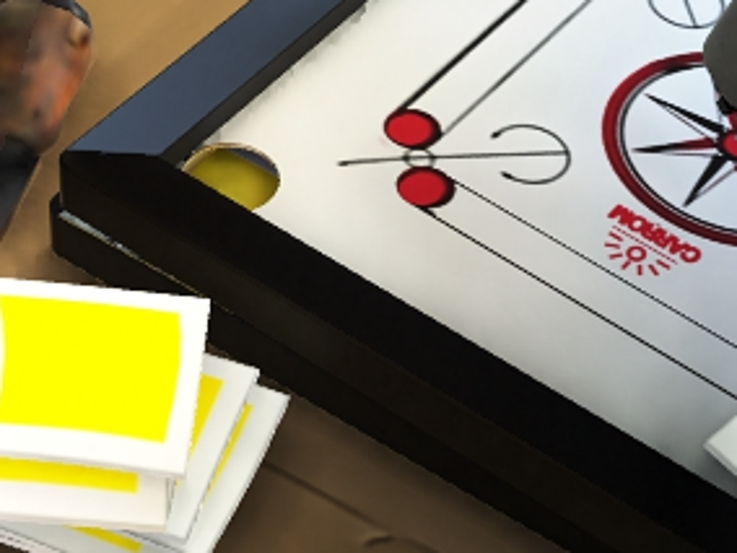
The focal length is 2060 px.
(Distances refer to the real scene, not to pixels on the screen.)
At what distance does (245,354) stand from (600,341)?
16.9cm

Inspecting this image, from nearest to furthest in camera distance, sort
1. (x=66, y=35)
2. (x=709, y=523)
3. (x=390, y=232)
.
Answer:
1. (x=709, y=523)
2. (x=390, y=232)
3. (x=66, y=35)

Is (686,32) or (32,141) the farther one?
(686,32)

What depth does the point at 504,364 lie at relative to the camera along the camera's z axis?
0.93 meters

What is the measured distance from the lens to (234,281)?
95.3cm

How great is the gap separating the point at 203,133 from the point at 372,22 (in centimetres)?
13.2

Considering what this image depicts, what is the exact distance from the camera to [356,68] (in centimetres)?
107.4

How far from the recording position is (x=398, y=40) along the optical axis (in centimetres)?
109.2

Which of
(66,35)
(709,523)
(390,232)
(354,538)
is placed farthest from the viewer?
(66,35)

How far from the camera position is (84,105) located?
1105 millimetres

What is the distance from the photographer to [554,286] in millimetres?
985

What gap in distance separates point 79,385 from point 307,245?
0.14 m

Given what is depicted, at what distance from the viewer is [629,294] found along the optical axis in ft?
3.23

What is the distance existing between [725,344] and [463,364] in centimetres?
13.4

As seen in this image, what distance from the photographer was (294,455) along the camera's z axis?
0.96m

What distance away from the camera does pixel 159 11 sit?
116.4 cm

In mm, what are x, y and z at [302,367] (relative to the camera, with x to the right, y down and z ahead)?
(-31, 43, 966)

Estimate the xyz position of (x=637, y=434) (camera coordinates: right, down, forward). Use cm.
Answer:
(12.1, 7.1, 92.9)

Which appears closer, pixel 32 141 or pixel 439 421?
pixel 439 421

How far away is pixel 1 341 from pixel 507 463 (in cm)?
23.0

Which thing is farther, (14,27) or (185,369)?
(14,27)

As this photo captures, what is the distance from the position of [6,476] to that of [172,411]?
7.6cm

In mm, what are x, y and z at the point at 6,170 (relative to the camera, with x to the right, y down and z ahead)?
(-183, -54, 1035)
